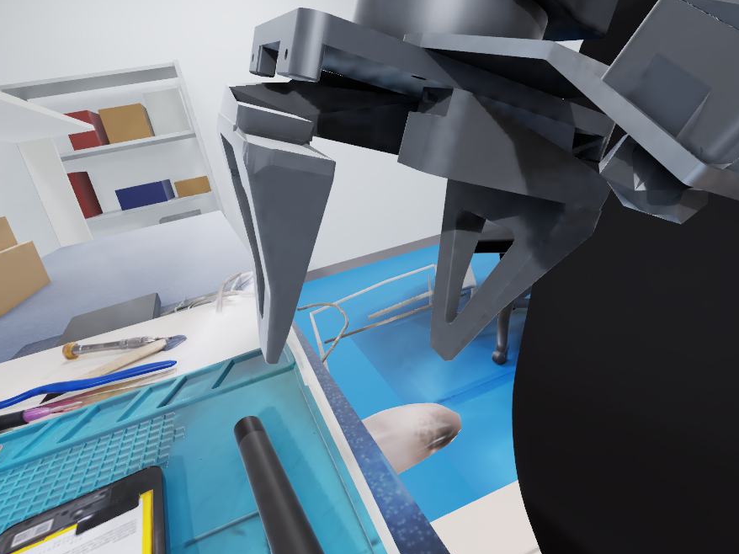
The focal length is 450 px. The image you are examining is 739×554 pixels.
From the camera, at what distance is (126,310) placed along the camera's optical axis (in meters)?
0.680

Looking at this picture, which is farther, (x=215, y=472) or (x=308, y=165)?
(x=215, y=472)

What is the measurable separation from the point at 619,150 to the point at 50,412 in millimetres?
423

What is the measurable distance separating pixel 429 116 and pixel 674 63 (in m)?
0.062

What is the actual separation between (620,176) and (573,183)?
0.071 meters

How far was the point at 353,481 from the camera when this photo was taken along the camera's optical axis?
0.214 m

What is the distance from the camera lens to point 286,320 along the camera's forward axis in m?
0.137

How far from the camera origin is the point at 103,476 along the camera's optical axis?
0.866 feet

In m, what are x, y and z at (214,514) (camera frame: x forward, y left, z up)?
(0.215, 0.074, -0.113)

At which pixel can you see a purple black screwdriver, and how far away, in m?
(27, 416), 0.351 m

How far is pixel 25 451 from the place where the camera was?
0.308 meters

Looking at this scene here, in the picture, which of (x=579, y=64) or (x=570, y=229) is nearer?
(x=579, y=64)

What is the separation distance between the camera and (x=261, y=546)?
0.193m

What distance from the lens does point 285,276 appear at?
0.407ft

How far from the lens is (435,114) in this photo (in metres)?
0.120

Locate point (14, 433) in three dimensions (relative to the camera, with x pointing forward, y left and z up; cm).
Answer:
(33.1, 25.5, -11.2)

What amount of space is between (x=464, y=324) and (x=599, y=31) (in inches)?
4.10

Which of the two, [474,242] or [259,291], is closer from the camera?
[259,291]
